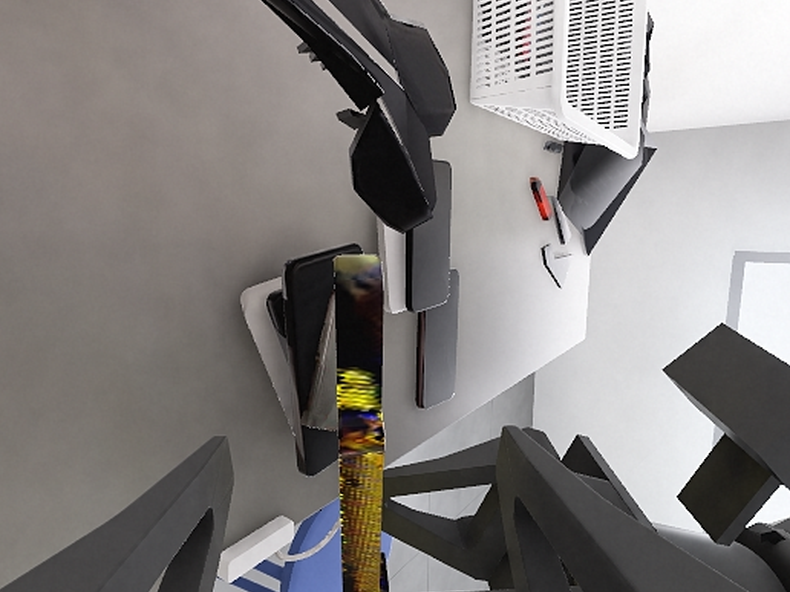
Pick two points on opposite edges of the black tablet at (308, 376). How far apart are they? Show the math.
True size ~ 16.0 cm
Edge pixels: (297, 467), (324, 249)
Size in the image = sqrt((324 - 297)**2 + (467 - 249)**2) = 220 px
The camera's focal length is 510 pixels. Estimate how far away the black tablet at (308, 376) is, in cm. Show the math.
Distance = focal length * true size / size in the image = 510 * 16.0 / 220 = 37.1 cm
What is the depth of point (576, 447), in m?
0.22
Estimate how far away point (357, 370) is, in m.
0.12
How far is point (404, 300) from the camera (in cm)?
49.3
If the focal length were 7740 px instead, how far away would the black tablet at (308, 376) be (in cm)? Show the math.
Distance = focal length * true size / size in the image = 7740 * 16.0 / 220 = 562.9 cm
